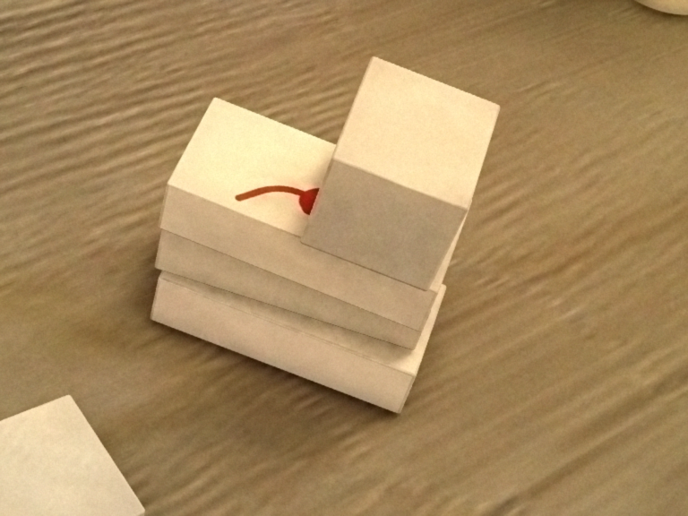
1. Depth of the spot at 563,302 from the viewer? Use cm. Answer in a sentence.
The estimated depth of the spot at 563,302 from the camera is 38.4 centimeters.
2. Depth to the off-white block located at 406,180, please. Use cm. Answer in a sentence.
Along the camera's viewing axis, the off-white block located at 406,180 is 29.3 centimeters out.
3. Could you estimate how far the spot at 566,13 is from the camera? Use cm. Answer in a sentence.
Relative to the camera, the spot at 566,13 sits at a depth of 46.8 centimeters.
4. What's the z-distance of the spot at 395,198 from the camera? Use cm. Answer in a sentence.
The camera is separated from the spot at 395,198 by 29.5 centimeters.
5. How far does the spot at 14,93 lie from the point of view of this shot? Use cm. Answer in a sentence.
The spot at 14,93 sits 38.9 centimeters from the camera.
